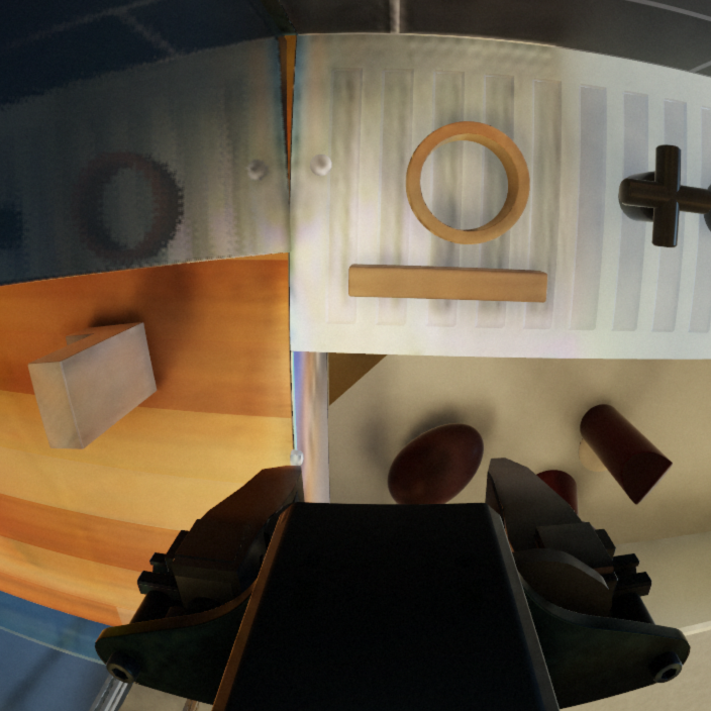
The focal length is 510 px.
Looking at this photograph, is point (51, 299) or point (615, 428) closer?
point (51, 299)

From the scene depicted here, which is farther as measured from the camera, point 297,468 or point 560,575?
point 297,468

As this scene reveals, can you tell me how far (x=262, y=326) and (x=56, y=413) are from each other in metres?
0.080

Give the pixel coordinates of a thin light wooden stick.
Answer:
[423,281]

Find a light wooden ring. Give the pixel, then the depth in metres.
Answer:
(492, 229), 0.153 metres

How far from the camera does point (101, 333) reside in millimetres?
171

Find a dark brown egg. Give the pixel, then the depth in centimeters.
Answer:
(445, 466), 25.4 centimeters

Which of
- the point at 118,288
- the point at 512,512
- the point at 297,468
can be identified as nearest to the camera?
the point at 512,512

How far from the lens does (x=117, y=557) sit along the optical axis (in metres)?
0.223

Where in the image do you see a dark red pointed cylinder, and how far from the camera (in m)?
(630,451), 0.220 m

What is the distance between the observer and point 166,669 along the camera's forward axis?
7.1 centimetres

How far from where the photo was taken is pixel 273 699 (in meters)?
0.033

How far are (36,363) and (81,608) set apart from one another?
0.185 m

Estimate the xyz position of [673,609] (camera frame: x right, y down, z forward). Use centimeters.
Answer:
(18.2, 15.5, 23.3)

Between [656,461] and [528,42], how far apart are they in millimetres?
192

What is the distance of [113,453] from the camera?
20.6 cm

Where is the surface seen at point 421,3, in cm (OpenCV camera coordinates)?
(1.8, -10.3, 12.3)

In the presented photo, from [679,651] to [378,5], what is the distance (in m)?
0.175

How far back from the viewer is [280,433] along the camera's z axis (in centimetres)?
19.5

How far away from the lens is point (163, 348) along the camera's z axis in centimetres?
19.0

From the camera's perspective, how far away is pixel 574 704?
0.068m
